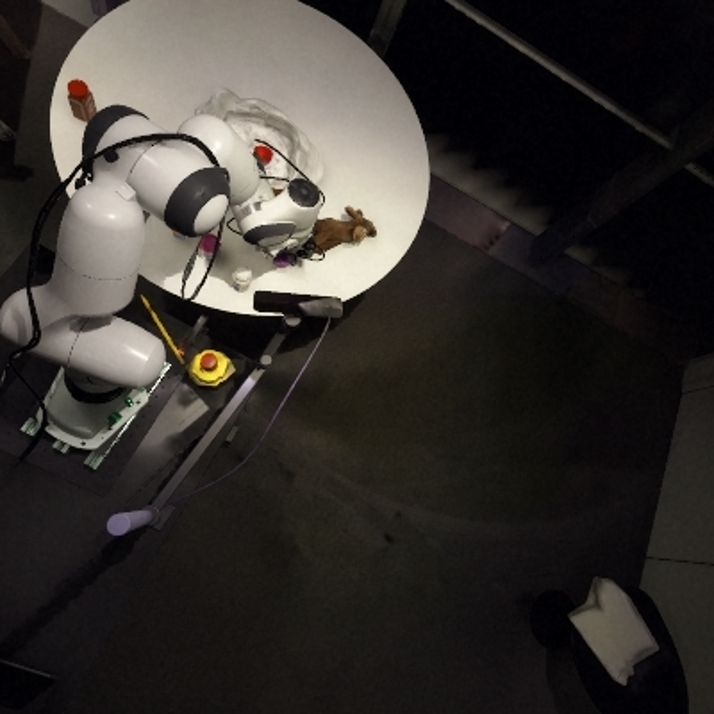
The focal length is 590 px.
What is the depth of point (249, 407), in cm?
215.4
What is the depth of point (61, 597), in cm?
121.1
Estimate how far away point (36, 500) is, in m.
1.234
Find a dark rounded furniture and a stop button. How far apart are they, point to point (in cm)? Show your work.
Dark rounded furniture: at (664, 698), depth ≈ 191.9 cm
Stop button: at (211, 363), depth ≈ 131.2 cm
Difference in the image plane ≈ 167.9 cm
Depth difference = 191.9 - 131.2 = 60.7 cm
Straight-line distance = √(difference in the image plane² + depth difference²) = √(167.9² + 60.7²) = 178.5 cm
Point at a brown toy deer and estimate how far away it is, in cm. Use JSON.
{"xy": [334, 227], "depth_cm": 155.5}
